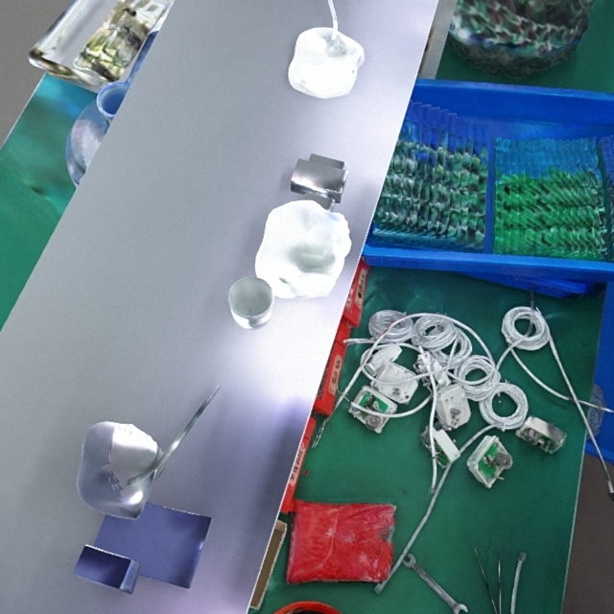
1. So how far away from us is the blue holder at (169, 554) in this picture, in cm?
68 centimeters.
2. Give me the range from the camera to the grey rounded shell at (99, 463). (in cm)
65 centimeters.
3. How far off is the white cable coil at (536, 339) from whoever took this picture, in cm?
130 centimeters.
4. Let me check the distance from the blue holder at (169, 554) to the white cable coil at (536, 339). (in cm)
83 centimeters.
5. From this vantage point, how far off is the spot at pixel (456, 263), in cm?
122 centimeters.
